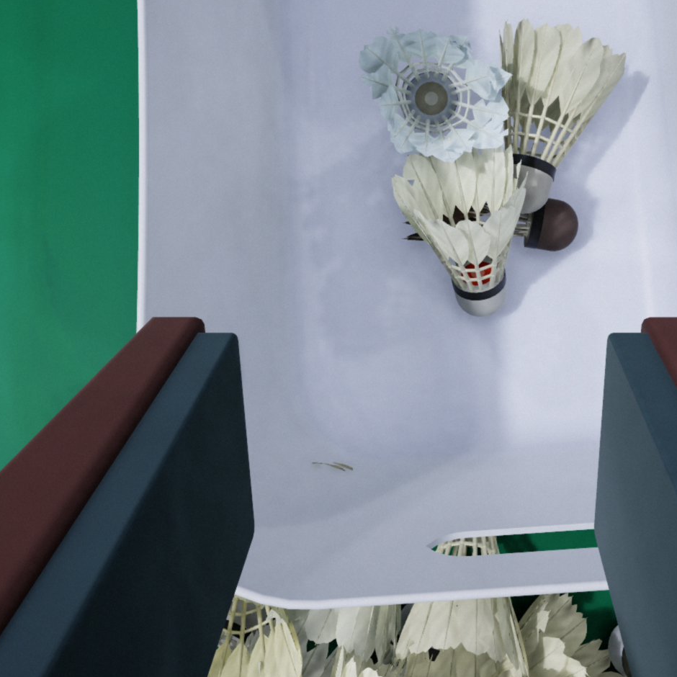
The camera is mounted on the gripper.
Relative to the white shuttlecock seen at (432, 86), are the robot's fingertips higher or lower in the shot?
Lower.
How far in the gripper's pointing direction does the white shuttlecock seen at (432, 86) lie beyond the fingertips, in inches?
14.5
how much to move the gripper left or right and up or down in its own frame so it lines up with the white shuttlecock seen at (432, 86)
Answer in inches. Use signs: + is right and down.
(-0.2, 0.9)
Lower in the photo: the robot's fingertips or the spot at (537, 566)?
The spot at (537, 566).
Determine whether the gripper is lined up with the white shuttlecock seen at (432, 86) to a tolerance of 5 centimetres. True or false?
True.
